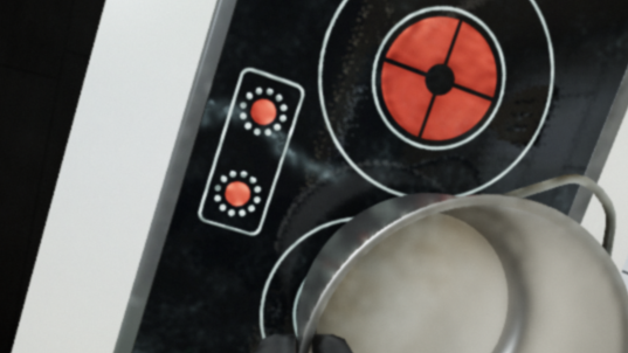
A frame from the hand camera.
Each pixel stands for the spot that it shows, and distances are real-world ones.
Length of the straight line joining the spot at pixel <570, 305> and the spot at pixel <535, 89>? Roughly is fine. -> They're about 10 centimeters apart.
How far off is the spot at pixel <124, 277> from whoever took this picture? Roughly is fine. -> The depth is 19 centimeters.
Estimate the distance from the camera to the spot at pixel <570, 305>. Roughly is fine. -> 18 centimeters from the camera.
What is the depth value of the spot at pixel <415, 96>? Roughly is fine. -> The depth is 19 centimeters.
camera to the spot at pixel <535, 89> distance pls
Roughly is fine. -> Roughly 20 centimeters.
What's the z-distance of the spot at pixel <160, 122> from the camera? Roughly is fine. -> Depth: 18 centimeters.
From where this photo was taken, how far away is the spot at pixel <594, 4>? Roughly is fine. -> About 20 centimeters from the camera.
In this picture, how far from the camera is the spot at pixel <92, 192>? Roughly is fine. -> 18 centimeters, roughly.
